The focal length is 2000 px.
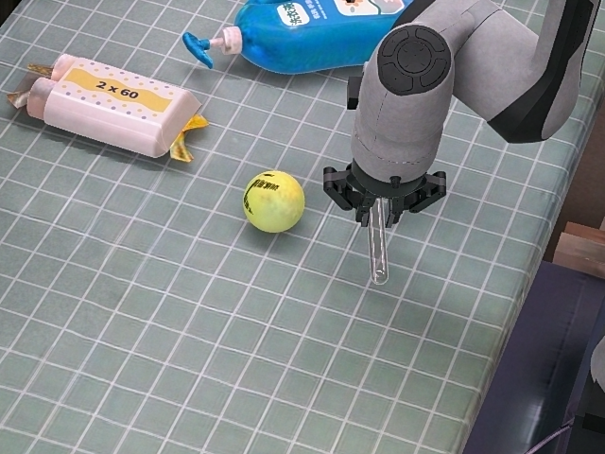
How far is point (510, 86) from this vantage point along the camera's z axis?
6.235 ft

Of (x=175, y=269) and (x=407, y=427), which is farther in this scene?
(x=175, y=269)

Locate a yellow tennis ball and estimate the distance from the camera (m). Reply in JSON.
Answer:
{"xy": [264, 206], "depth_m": 2.137}

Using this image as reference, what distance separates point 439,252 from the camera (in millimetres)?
2179

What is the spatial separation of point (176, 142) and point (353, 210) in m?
0.21

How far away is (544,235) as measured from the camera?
2220 mm

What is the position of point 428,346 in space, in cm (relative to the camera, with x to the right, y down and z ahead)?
(13.0, 12.4, 207.0)

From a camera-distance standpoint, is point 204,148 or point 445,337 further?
point 204,148

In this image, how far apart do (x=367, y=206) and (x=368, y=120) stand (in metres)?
0.21

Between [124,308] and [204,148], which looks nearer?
[124,308]

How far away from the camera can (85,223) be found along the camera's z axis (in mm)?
2168

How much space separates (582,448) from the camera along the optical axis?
204.5 centimetres

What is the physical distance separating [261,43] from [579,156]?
39.5 centimetres

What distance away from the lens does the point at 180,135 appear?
2.25 meters

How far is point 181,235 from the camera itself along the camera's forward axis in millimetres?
2166

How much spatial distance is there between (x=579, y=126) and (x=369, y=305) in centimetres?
41.4

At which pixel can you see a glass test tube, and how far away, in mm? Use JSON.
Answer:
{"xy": [377, 243], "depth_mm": 2137}

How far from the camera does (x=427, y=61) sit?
1.86 m

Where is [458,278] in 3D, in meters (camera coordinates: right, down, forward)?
(0.168, 0.055, 2.151)
